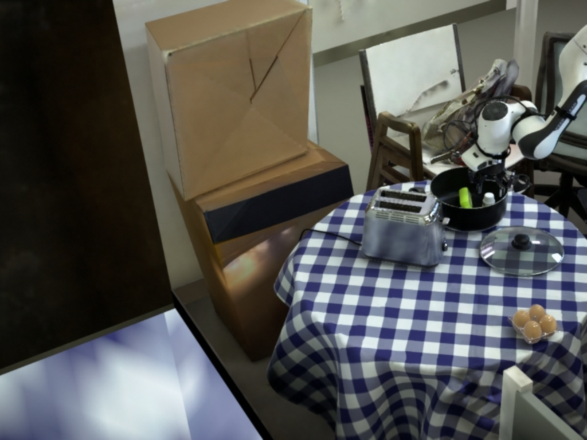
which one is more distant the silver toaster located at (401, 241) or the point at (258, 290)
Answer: The point at (258, 290).
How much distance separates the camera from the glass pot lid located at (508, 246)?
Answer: 8.9 ft.
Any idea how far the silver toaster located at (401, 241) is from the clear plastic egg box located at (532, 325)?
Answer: 1.6 ft.
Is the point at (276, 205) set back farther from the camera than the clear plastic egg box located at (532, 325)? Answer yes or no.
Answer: Yes.
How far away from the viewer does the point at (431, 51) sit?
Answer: 12.2 ft.
